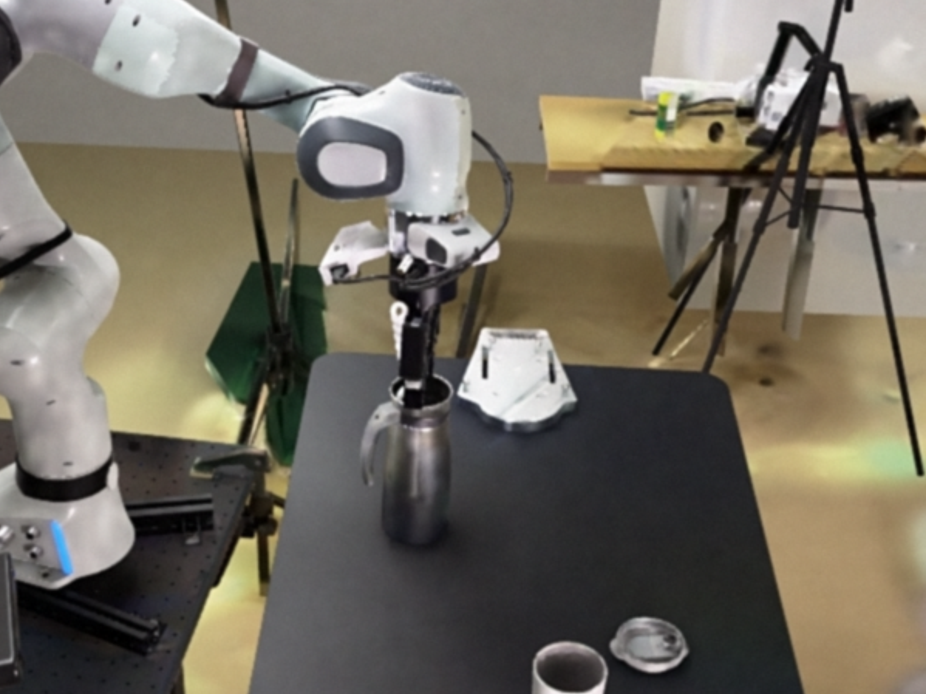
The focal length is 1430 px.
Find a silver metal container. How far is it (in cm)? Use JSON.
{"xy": [411, 523], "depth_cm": 195.9}
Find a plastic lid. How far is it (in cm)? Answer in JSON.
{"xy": [663, 640], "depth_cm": 182.8}
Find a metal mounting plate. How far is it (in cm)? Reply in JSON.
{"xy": [517, 401], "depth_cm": 225.5}
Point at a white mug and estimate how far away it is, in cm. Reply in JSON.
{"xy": [566, 673], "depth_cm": 167.7}
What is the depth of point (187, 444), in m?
2.08
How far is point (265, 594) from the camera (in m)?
2.12
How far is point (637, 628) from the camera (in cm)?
185.5
